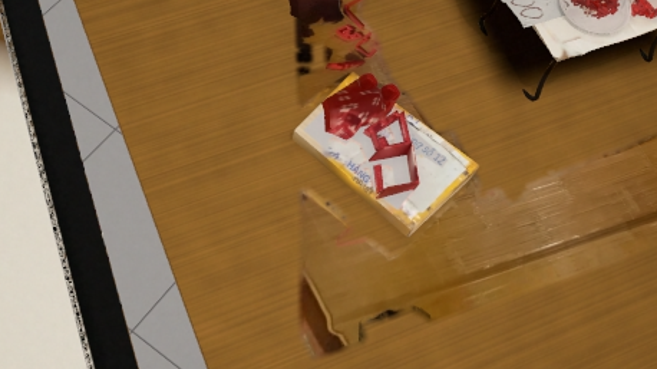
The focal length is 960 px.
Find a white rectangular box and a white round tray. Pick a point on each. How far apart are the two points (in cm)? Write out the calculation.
White rectangular box: pixel (435, 167), depth ≈ 236.7 cm
White round tray: pixel (610, 20), depth ≈ 236.2 cm
Offset in the image plane ≈ 56.1 cm
Depth offset = 236.7 - 236.2 = 0.5 cm
Straight-line distance = √(offset in the image plane² + depth offset²) = √(56.1² + 0.5²) = 56.1 cm
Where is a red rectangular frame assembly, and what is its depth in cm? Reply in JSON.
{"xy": [637, 6], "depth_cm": 236.6}
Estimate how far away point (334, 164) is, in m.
2.348
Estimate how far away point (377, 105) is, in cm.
240.4
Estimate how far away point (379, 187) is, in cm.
232.2
